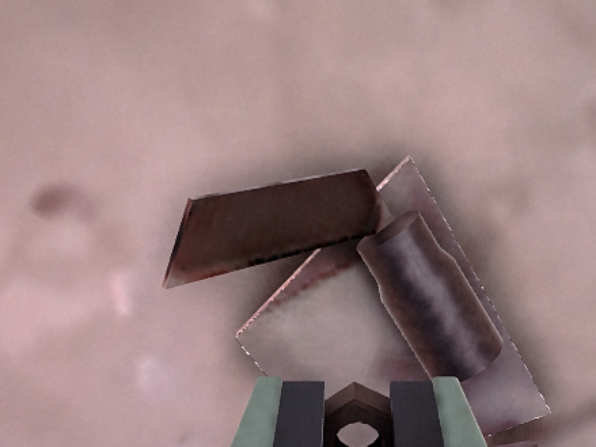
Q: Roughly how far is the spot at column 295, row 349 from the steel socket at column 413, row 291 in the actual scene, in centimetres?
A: 3.8 centimetres
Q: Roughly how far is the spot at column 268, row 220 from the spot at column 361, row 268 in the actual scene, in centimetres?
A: 3.2 centimetres
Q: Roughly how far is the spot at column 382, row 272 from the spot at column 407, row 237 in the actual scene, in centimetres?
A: 1.0 centimetres
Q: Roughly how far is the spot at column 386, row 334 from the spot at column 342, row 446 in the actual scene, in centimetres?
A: 6.0 centimetres
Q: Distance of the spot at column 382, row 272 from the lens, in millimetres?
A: 195 millimetres
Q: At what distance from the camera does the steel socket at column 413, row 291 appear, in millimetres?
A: 192 millimetres
